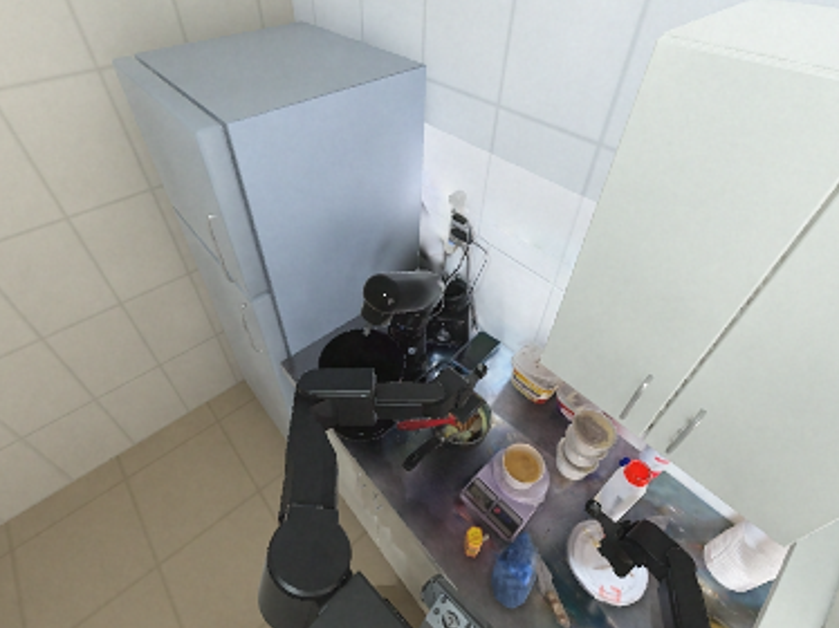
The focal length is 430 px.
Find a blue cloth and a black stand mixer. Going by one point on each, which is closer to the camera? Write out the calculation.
Blue cloth: pixel (512, 566), depth ≈ 98.6 cm
Black stand mixer: pixel (418, 292), depth ≈ 111.0 cm
Compare the depths: 98.6 < 111.0
Answer: blue cloth
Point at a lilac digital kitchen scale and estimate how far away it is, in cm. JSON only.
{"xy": [501, 496], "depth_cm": 110.0}
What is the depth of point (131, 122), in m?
1.41
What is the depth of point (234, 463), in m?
2.07
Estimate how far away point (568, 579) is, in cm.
98.8
